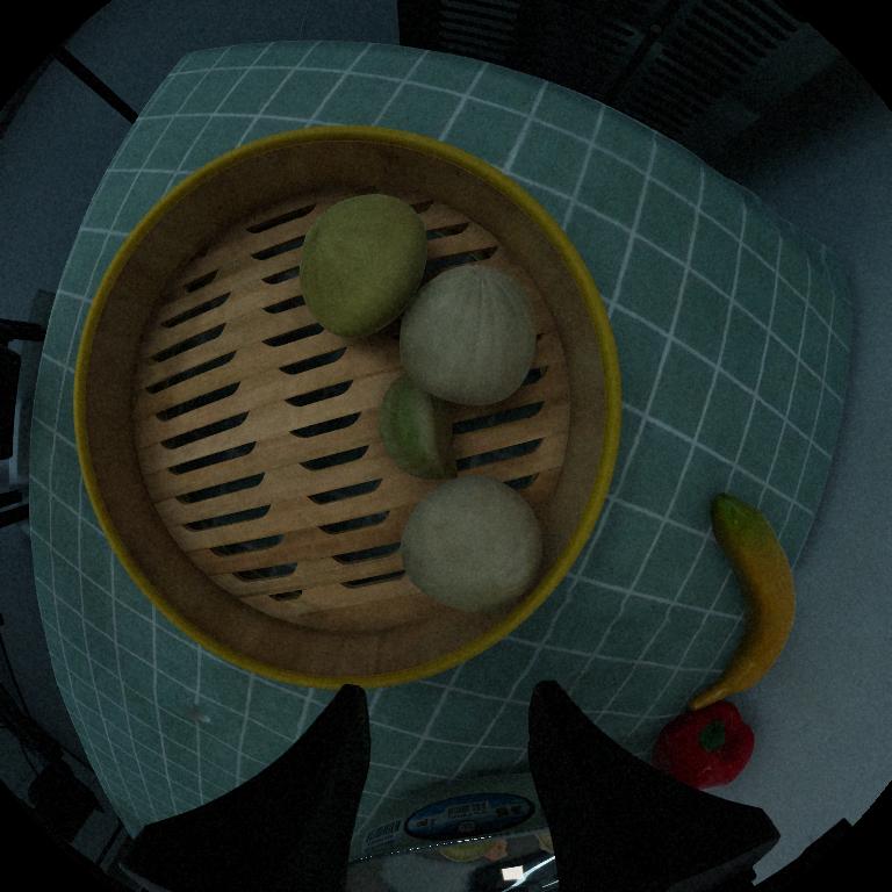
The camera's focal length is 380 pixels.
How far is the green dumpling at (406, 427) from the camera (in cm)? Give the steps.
True size ~ 2.8 cm
Edges: (379, 431), (451, 423)
Size in pixels = sqrt((451 - 379)**2 + (431 - 423)**2) = 72 px
Distance from the camera = focal length * true size / size in pixels = 380 * 2.8 / 72 = 14.8 cm
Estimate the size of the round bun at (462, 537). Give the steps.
True size ~ 4.8 cm
Edges: (413, 511), (534, 577)
Size in pixels = sqrt((534 - 413)**2 + (577 - 511)**2) = 138 px
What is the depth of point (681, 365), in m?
0.181
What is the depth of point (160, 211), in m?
0.102
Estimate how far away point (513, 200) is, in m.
0.110
